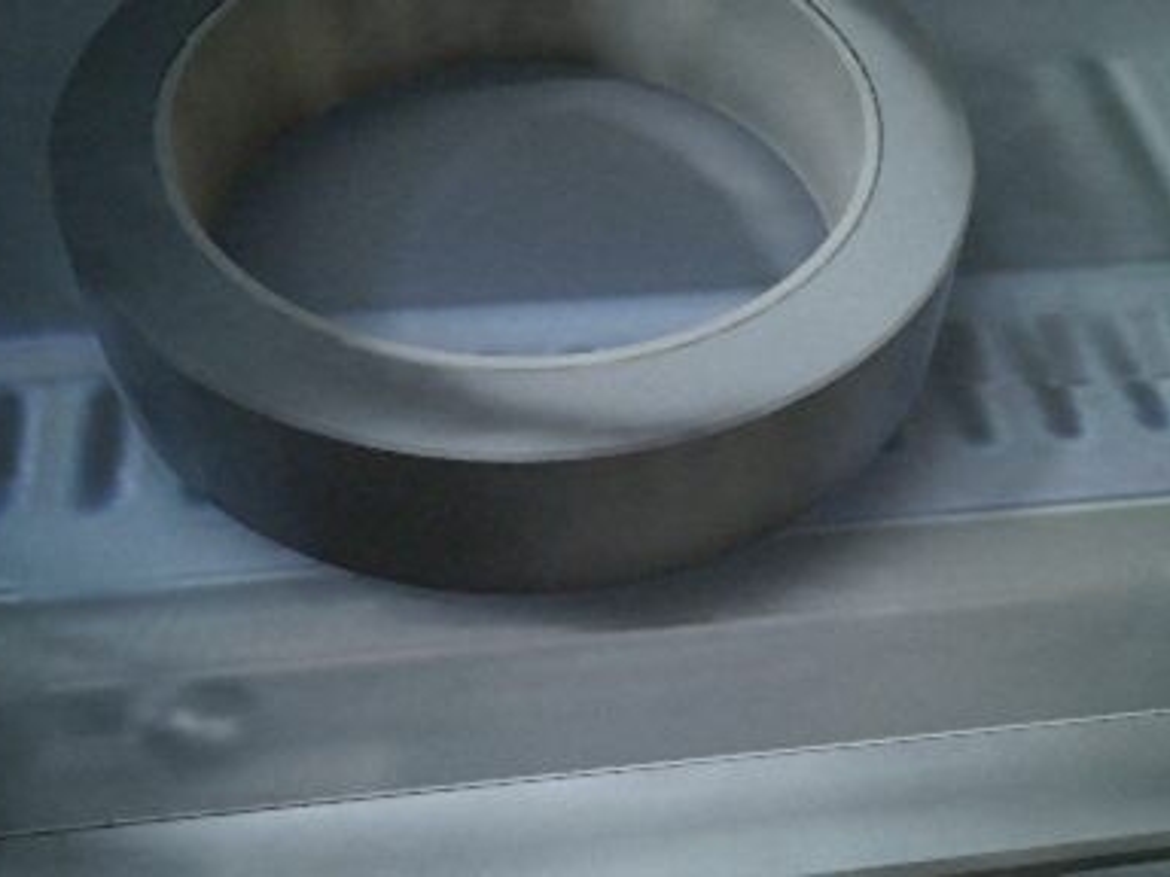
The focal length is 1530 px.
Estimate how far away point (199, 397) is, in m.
0.15
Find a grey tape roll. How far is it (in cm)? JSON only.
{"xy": [546, 458], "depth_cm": 14.2}
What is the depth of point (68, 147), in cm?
16.5
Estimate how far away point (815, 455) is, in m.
0.16
